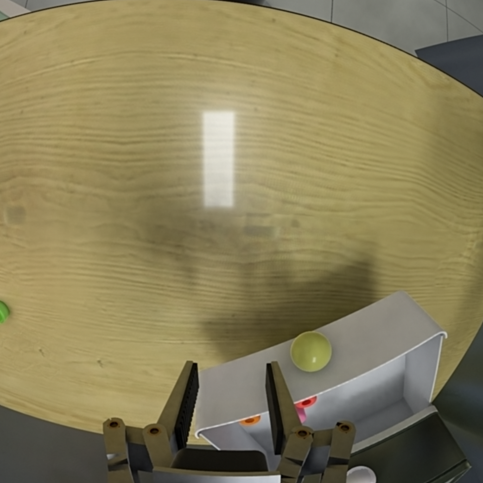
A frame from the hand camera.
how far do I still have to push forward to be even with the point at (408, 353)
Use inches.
About 2.3 in.
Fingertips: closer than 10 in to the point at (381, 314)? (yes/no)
Yes.
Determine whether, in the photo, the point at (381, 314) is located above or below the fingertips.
Above.
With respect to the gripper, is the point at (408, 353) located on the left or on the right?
Right.
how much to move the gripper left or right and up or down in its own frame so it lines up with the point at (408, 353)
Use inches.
Right: 6.9 in, then down: 1.3 in.
